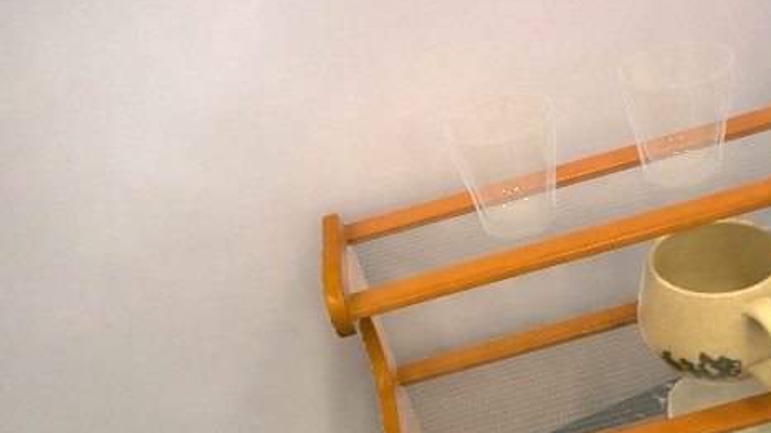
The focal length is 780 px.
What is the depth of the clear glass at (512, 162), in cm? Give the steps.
True size ≈ 9.0 cm
Endpoints: (491, 96), (536, 232)
Apparent size = √((536 − 491)² + (232 − 96)²) = 143 px
Depth = focal length × true size ÷ apparent size = 780 × 9.0 ÷ 143 = 49.1 cm
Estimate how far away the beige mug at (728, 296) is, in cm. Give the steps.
True size ≈ 11.4 cm
Endpoints: (716, 385), (739, 220)
Apparent size = √((739 − 716)² + (385 − 220)²) = 167 px
Depth = focal length × true size ÷ apparent size = 780 × 11.4 ÷ 167 = 53.2 cm
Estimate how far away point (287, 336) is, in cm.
59.8
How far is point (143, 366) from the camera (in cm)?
57.2
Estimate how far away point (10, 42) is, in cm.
43.9
